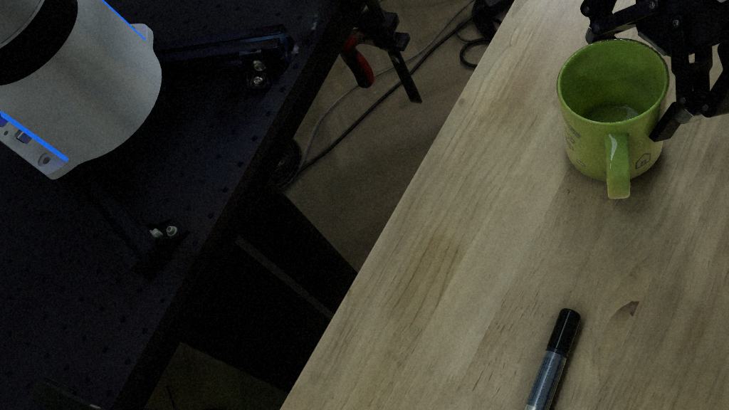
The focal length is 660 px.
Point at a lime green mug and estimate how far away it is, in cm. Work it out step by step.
Pixel: (614, 106)
Opposite edges: (601, 180), (618, 37)
Apparent size = sqrt((618 - 601)**2 + (180 - 37)**2) = 144 px
Real size ~ 12.4 cm
Depth = focal length * real size / apparent size = 660 * 12.4 / 144 = 56.8 cm
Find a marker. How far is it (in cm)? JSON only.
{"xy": [552, 376], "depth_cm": 51.7}
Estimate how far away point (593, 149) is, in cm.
55.3
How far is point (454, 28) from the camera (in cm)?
162.6
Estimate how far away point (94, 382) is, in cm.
58.7
